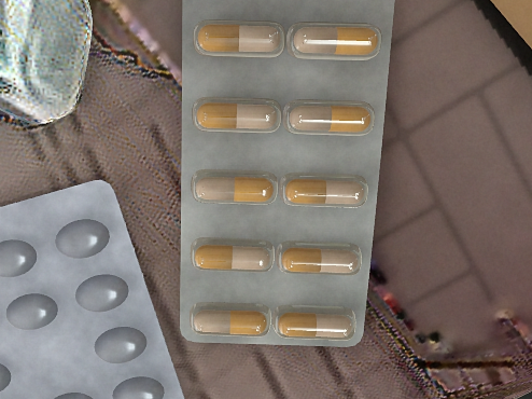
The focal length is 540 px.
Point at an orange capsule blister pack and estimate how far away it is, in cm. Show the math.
Location: (285, 168)
Edge pixels: (181, 159), (380, 163)
Size in the image = √((380 − 181)² + (163 − 159)²) = 199 px
Real size ≈ 5.5 cm
Depth = focal length × real size / size in the image = 540 × 5.5 / 199 = 14.9 cm
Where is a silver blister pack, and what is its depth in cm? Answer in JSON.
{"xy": [29, 313], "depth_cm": 16.0}
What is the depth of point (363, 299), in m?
0.160
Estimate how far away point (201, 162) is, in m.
0.152
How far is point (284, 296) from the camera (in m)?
0.160
